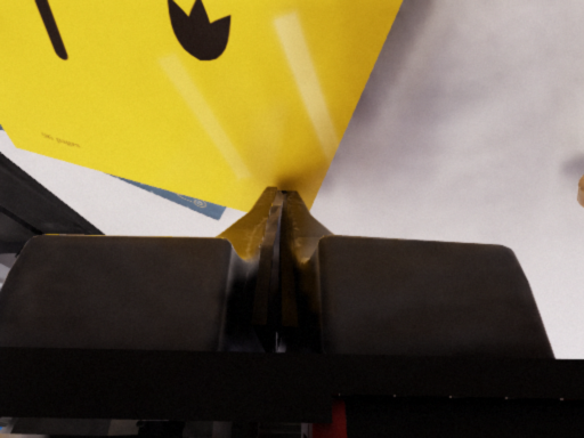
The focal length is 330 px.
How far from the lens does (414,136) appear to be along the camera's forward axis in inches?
5.81

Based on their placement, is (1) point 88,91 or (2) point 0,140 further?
(2) point 0,140

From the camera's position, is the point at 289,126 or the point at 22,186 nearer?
the point at 289,126

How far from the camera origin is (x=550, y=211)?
0.17 metres

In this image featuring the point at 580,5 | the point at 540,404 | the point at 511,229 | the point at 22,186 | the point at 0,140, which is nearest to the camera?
the point at 540,404

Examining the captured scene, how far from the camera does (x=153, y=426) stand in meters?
0.07

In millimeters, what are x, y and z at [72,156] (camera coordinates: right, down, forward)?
(-108, -30, 161)

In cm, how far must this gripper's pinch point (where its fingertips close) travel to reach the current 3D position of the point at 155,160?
6.2

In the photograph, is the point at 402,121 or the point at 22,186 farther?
the point at 22,186

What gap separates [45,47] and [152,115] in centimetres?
3.9

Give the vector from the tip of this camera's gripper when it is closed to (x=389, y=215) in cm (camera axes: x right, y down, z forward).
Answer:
(6.1, 1.2, 5.3)

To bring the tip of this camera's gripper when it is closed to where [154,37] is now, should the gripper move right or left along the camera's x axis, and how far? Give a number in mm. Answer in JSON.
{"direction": "left", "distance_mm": 40}

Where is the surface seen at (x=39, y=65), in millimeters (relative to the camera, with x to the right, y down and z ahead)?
(-93, -56, 121)

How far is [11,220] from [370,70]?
33.9 centimetres

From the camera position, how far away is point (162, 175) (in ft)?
0.52

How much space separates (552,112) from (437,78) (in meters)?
0.05

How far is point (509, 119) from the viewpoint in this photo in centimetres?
13.3

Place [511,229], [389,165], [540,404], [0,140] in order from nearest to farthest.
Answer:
1. [540,404]
2. [389,165]
3. [511,229]
4. [0,140]

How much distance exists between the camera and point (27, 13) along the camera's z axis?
105 mm

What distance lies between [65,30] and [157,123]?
40 mm

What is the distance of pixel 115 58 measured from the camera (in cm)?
11.3

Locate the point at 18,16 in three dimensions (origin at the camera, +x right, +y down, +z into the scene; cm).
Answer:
(-8.9, -6.6, 10.7)

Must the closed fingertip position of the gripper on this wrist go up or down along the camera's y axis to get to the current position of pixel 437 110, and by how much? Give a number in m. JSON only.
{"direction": "up", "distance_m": 0.031}

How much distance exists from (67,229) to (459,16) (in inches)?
13.01

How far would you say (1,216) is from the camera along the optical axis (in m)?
0.29

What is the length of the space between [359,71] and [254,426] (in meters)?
0.11

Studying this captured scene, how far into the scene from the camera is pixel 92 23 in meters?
0.10
